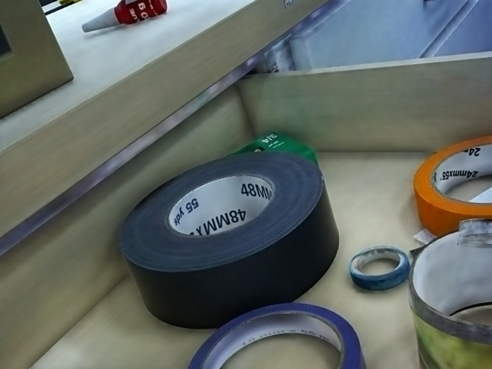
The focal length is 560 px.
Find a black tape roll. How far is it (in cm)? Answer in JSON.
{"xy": [271, 213], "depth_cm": 37.0}
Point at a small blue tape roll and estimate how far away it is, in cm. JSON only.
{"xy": [366, 255], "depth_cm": 36.9}
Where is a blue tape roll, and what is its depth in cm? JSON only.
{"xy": [277, 313], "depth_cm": 32.9}
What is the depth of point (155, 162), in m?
0.468
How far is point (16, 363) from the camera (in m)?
0.374
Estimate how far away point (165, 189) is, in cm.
44.7
